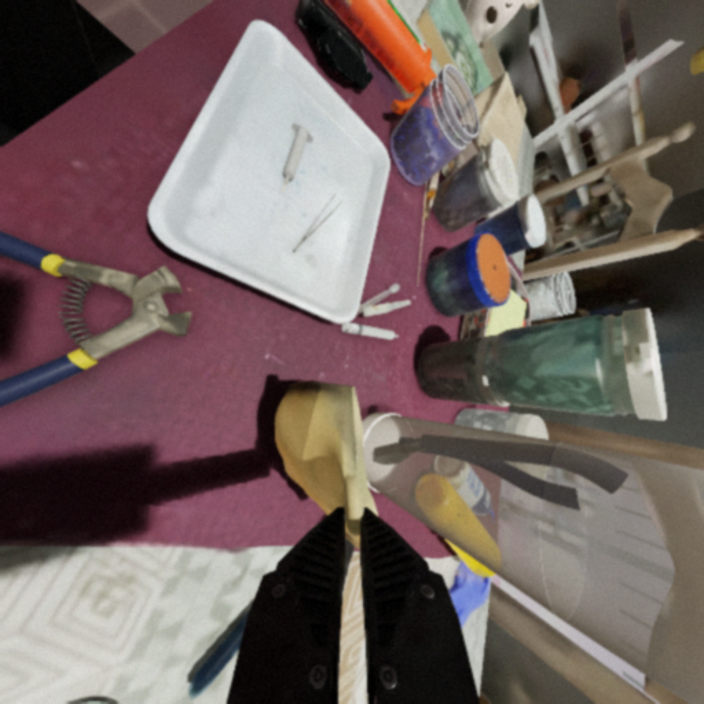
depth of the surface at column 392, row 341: 13.5 inches
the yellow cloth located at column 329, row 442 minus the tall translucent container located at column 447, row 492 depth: -0.9 inches
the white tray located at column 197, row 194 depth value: 8.1 inches
